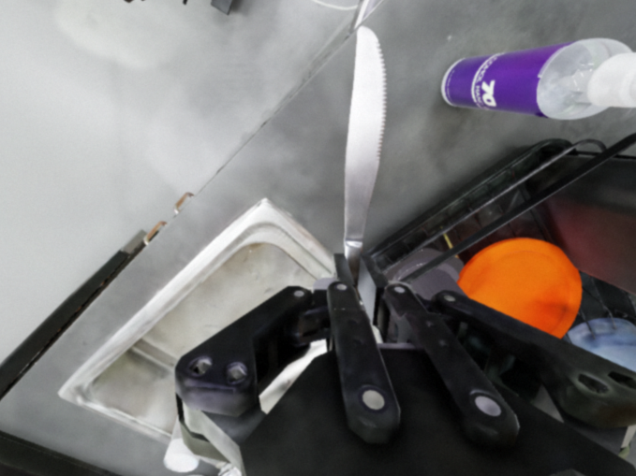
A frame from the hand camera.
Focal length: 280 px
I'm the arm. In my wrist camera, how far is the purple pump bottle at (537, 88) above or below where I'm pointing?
Up: 10.6 cm.
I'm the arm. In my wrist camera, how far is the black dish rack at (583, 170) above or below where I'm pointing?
Up: 4.9 cm.
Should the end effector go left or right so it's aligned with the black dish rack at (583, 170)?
Right.
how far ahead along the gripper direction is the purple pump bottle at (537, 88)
6.0 cm.
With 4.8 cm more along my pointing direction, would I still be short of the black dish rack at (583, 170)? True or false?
True.
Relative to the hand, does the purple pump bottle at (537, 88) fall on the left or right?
Right.
